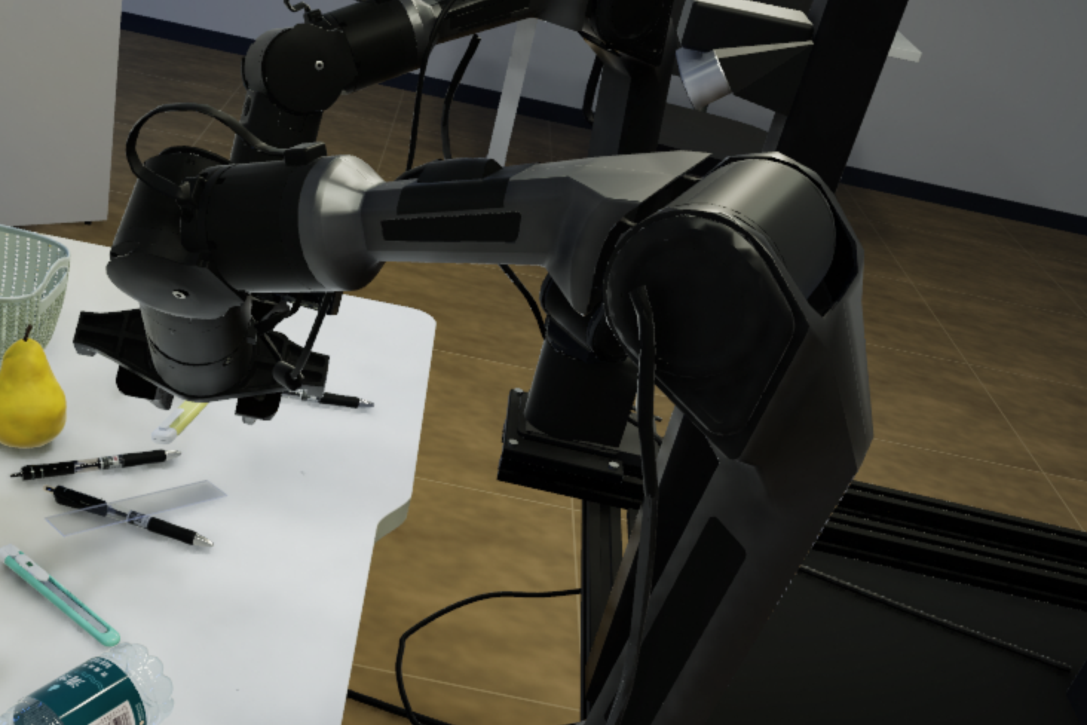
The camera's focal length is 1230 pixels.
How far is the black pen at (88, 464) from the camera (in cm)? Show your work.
Physical span ~ 14.8 cm
Edges: (6, 475), (181, 453)
Span in the image = sqrt((181 - 6)**2 + (475 - 453)**2) = 176 px
Depth = focal length * physical span / span in the image = 1230 * 14.8 / 176 = 103.4 cm
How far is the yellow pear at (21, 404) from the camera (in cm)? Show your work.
Physical span ~ 7.6 cm
Edges: (1, 362), (41, 445)
Span in the image = sqrt((41 - 1)**2 + (445 - 362)**2) = 92 px
Depth = focal length * physical span / span in the image = 1230 * 7.6 / 92 = 101.6 cm
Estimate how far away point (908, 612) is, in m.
1.069
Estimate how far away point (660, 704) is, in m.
0.513
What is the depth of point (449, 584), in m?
2.228
